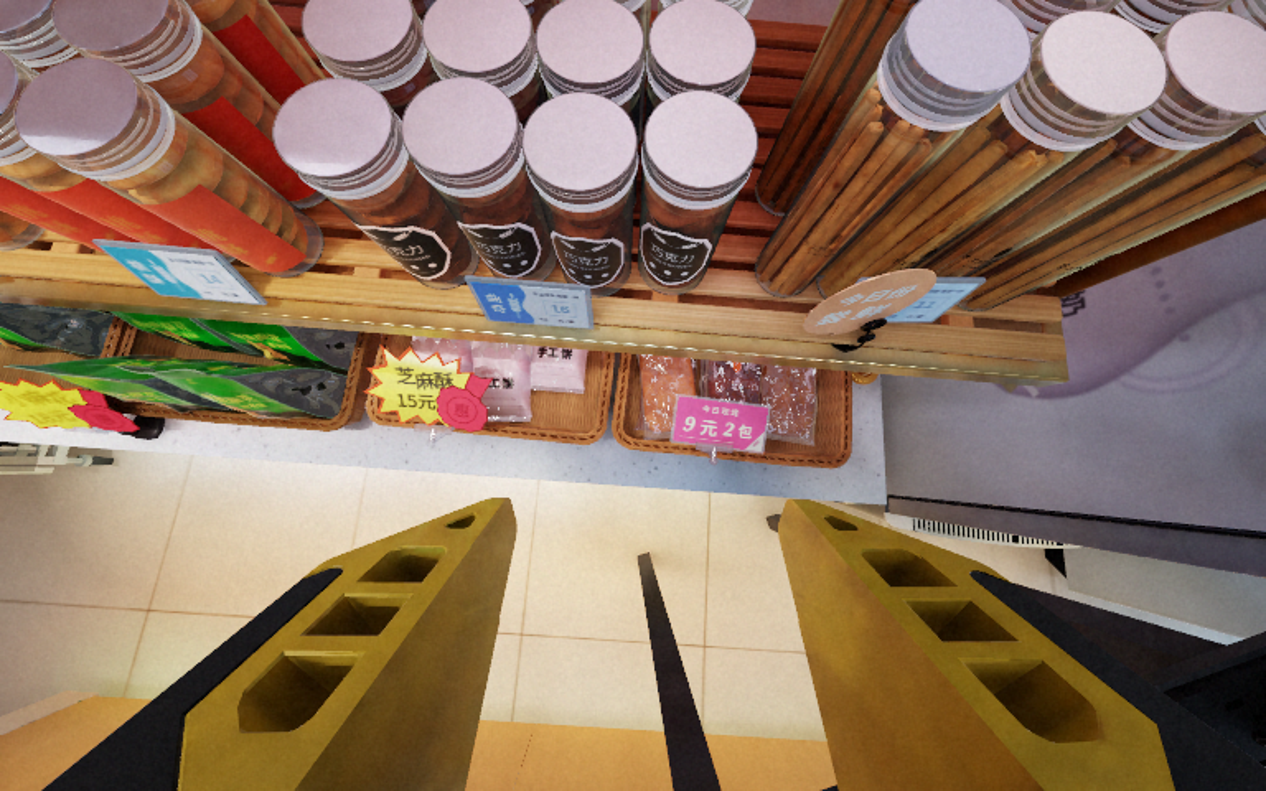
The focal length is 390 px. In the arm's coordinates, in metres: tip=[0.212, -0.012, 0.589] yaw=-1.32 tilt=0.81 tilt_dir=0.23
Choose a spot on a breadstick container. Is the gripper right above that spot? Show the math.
Breadstick container: pixel (841, 203)
Where the gripper would land: (627, 474)
Gap right in the picture ≈ 0.125 m
Gap up in the picture ≈ 0.169 m
Picture right, in the arm's axes = (cos(yaw), sin(yaw)) = (cos(-1.32), sin(-1.32)) = (0.248, -0.969)
Picture up, in the arm's axes = (-sin(yaw), cos(yaw)) = (0.969, 0.248)
Move = gap right × picture right + gap up × picture up = 0.125 × (0.248, -0.969) + 0.169 × (0.969, 0.248) = (0.195, -0.079) m
Target = tip + move = (0.212, -0.012) + (0.195, -0.079) = (0.407, -0.091) m
Length of the move = √(0.195² + (-0.079)²) = 0.210 m
Lined up (within 0.02 m)? 0.210 ≥ 0.02, so no
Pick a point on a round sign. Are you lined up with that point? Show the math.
Round sign: pixel (831, 318)
Where the gripper would land: (627, 474)
Gap right in the picture ≈ 0.159 m
Gap up in the picture ≈ 0.129 m
Picture right, in the arm's axes = (cos(yaw), sin(yaw)) = (cos(-1.32), sin(-1.32)) = (0.248, -0.969)
Picture up, in the arm's axes = (-sin(yaw), cos(yaw)) = (0.969, 0.248)
Move = gap right × picture right + gap up × picture up = 0.159 × (0.248, -0.969) + 0.129 × (0.969, 0.248) = (0.164, -0.122) m
Target = tip + move = (0.212, -0.012) + (0.164, -0.122) = (0.376, -0.134) m
Length of the move = √(0.164² + (-0.122)²) = 0.204 m
Lined up (within 0.02 m)? 0.204 ≥ 0.02, so no
